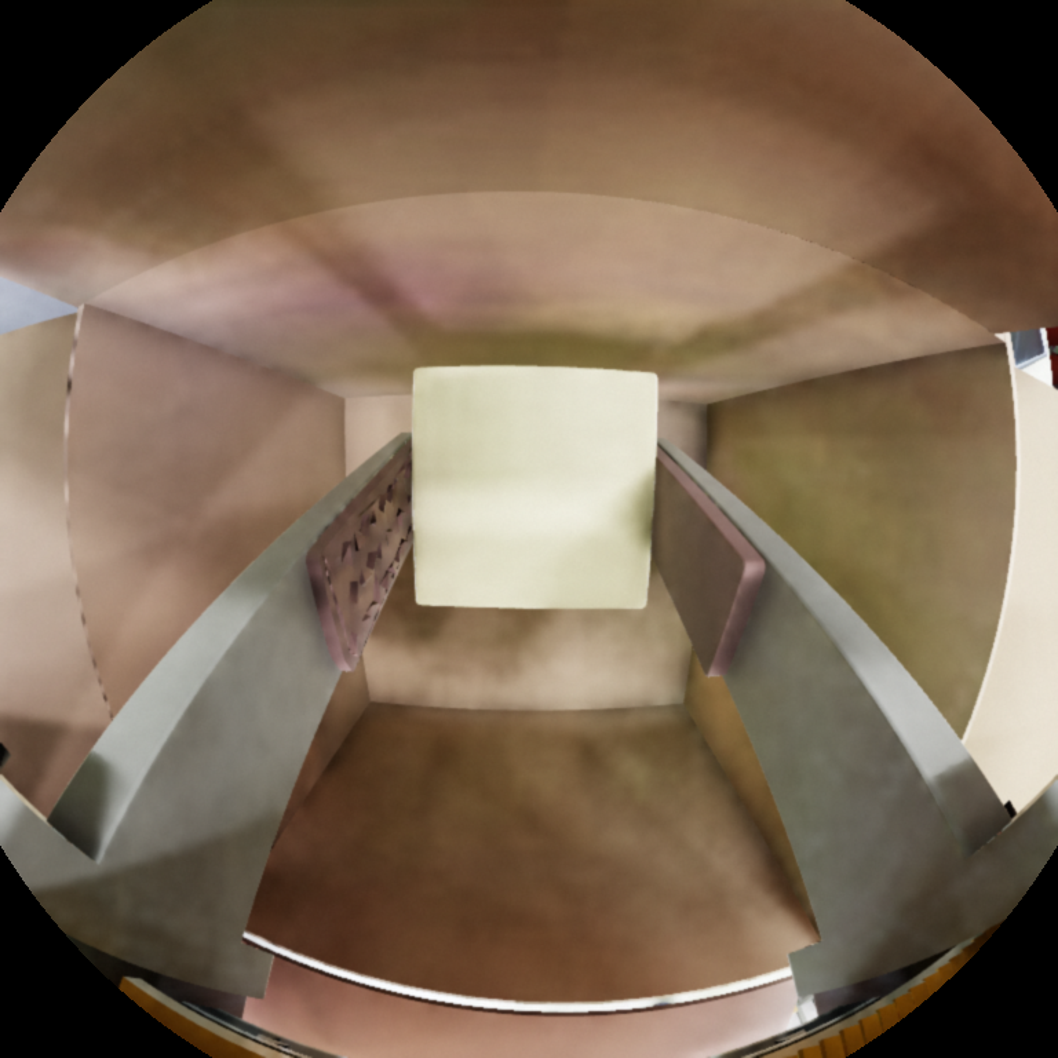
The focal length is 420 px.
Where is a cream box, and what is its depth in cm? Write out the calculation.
Pixel: (529, 506)
Opposite edges: (411, 487), (654, 487)
Size in the image = 654 - 411 = 243 px
Actual size: about 4.8 cm
Distance from the camera = focal length * actual size / size in the image = 420 * 4.8 / 243 = 8.3 cm
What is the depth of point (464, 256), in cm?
4.7
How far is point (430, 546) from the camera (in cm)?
8.4
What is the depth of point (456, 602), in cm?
8.6
